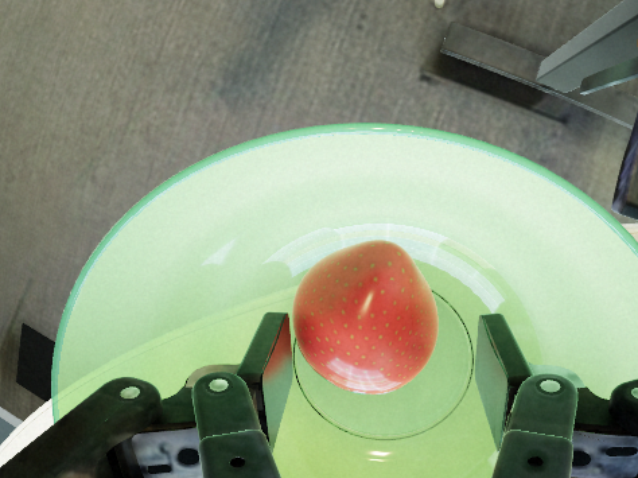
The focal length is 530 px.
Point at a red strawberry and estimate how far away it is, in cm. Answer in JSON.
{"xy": [364, 322], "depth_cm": 13.4}
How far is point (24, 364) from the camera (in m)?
1.334
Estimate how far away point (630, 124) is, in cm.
110.1
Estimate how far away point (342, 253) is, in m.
0.145
